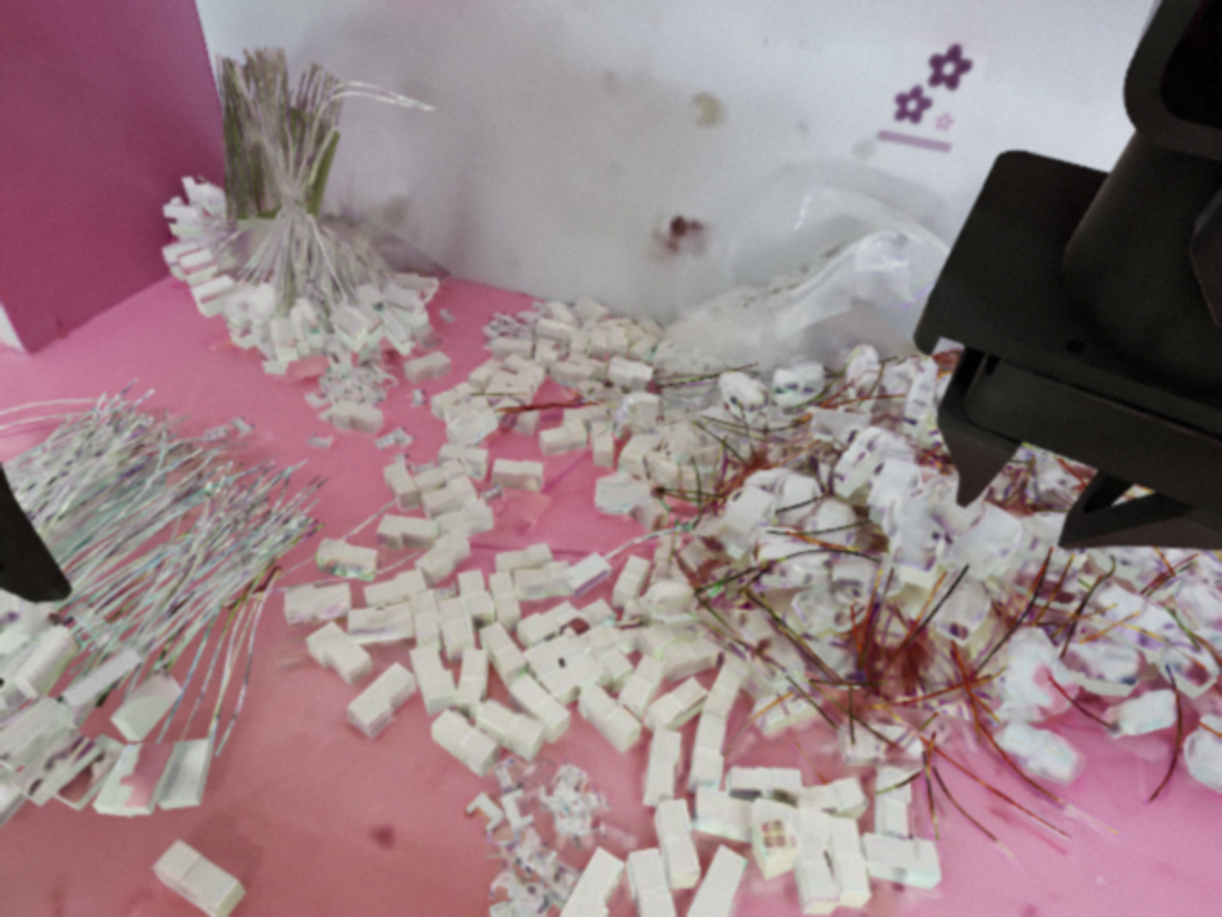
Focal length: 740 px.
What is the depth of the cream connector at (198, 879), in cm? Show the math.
Physical size ≈ 2.7 cm
Edge pixels: (162, 854), (235, 905)
Apparent size = √((235 - 162)² + (905 - 854)²) = 89 px
Depth = focal length × physical size / apparent size = 740 × 2.7 / 89 = 22.4 cm
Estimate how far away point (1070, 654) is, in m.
0.296
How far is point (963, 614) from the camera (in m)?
0.279
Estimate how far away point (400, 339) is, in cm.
41.6
